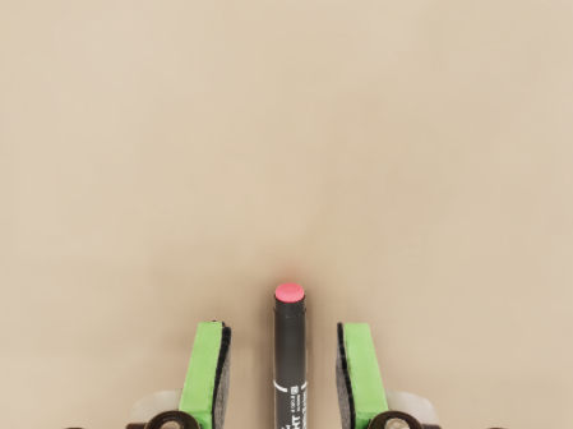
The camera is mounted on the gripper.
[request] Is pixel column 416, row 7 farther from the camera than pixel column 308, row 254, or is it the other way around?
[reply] Pixel column 308, row 254.
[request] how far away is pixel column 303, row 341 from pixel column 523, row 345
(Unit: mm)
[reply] 73 millimeters.
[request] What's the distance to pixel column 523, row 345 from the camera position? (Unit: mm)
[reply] 181 millimeters.
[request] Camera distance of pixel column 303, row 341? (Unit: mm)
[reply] 169 millimeters.
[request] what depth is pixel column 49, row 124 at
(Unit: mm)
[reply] 151 millimeters.
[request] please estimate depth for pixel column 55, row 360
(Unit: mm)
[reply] 181 millimeters.
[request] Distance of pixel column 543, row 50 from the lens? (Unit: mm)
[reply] 146 millimeters.
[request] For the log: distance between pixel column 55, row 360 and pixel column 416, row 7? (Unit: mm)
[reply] 151 millimeters.
